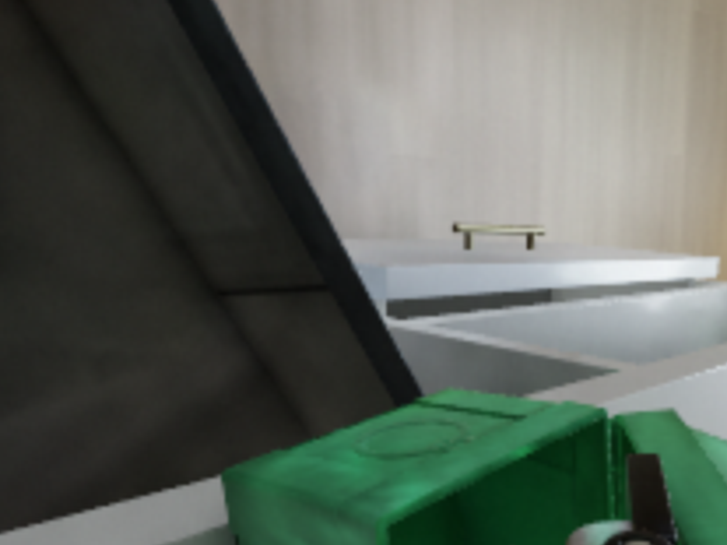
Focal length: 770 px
The surface at [324, 107] sits deeper in the scene than the surface at [26, 212], by 57.9 cm.
As the crow flies, the surface at [26, 212] to the surface at [50, 515] is 12.8 cm.
The estimated depth of the surface at [577, 26] from the camera is 124.5 cm.
From the viewpoint of this photo, the surface at [349, 406] is 41.3 cm away.
